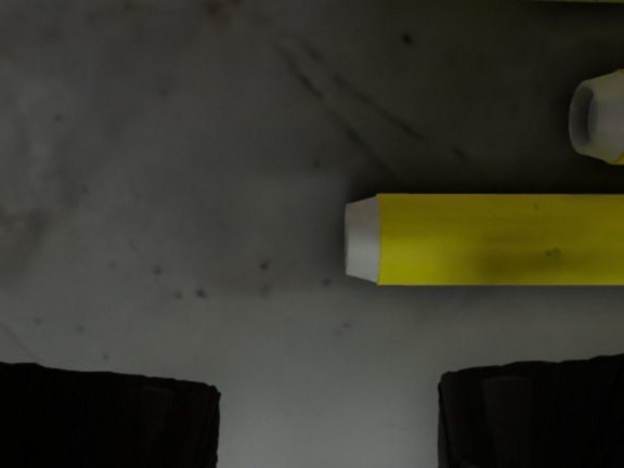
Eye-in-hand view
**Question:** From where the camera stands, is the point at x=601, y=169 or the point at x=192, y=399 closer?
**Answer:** The point at x=192, y=399

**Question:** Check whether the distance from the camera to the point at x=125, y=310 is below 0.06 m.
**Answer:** No

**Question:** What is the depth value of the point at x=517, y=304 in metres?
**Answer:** 0.115 m

